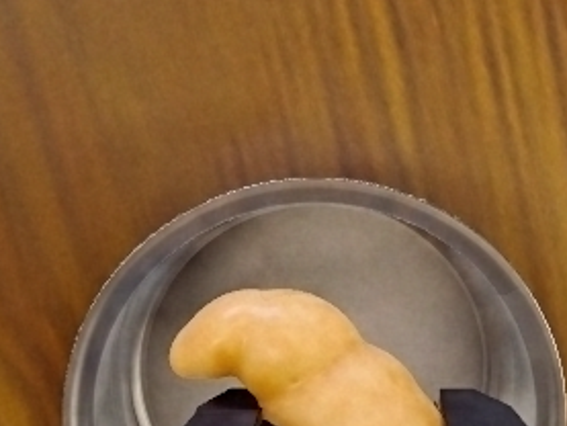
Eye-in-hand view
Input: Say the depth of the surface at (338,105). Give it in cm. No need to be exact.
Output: Close to 21 centimetres.
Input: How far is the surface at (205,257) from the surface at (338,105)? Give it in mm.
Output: Close to 45 millimetres.
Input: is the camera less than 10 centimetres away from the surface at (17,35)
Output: no
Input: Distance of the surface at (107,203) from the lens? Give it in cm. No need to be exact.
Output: Roughly 21 centimetres from the viewpoint.
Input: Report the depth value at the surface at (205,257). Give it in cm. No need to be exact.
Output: 22 centimetres from the camera.
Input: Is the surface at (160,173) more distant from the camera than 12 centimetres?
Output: yes
